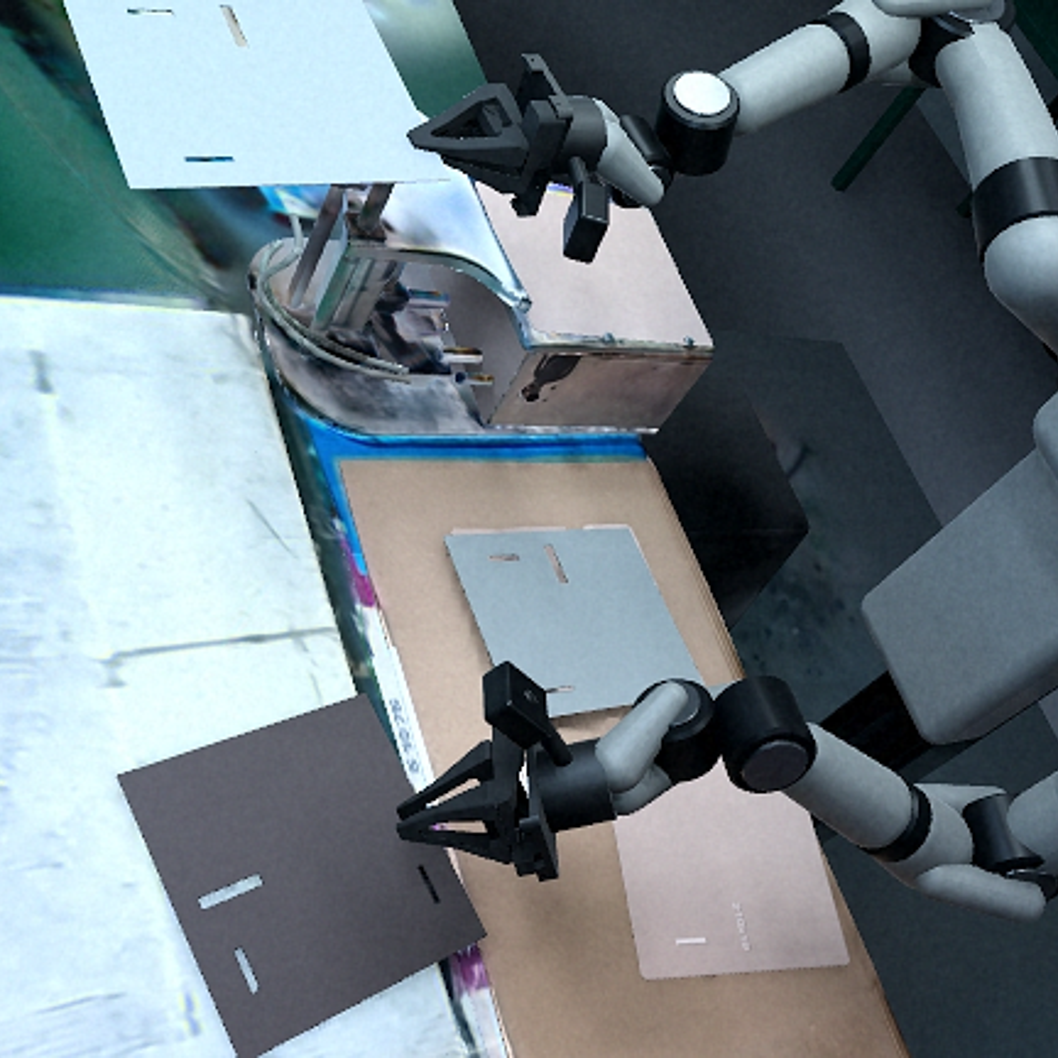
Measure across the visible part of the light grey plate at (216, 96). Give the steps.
Real size ≈ 20.7 cm
Opposite edges: (96, 94), (408, 94)
Apparent size = 408 − 96 = 312 px
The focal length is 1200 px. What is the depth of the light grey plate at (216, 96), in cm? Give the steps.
Depth = focal length × real size ÷ apparent size = 1200 × 20.7 ÷ 312 = 79.6 cm
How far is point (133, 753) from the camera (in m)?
0.84
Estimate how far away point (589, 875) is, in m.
0.97
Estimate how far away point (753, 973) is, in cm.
99.4
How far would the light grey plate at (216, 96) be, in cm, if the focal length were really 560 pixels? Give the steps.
Depth = focal length × real size ÷ apparent size = 560 × 20.7 ÷ 312 = 37.2 cm
